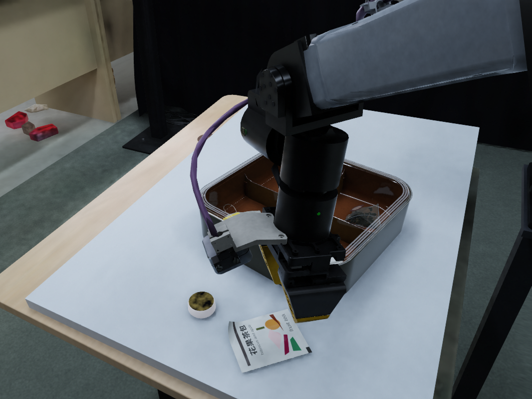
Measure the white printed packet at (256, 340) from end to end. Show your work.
Physical size: about 8.6 cm
Opposite edges: (232, 348), (298, 328)
Size in the image = sqrt((298 - 232)^2 + (348 - 328)^2) = 69 px
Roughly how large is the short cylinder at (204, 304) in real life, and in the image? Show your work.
Physical size: about 3.5 cm
Opposite edges: (188, 306), (215, 304)
Size in the image = sqrt((215 - 188)^2 + (306 - 304)^2) = 27 px
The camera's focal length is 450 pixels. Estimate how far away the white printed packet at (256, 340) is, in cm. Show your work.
Depth = focal length * physical size / size in the image = 450 * 8.6 / 69 = 56.1 cm
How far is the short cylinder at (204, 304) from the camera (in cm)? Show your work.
Depth = focal length * physical size / size in the image = 450 * 3.5 / 27 = 58.3 cm
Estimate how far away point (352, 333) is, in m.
0.552
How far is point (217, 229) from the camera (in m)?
0.427
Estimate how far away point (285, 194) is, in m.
0.431
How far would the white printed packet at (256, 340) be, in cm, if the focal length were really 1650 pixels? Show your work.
Depth = focal length * physical size / size in the image = 1650 * 8.6 / 69 = 205.7 cm
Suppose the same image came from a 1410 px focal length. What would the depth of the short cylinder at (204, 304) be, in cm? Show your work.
Depth = focal length * physical size / size in the image = 1410 * 3.5 / 27 = 182.8 cm
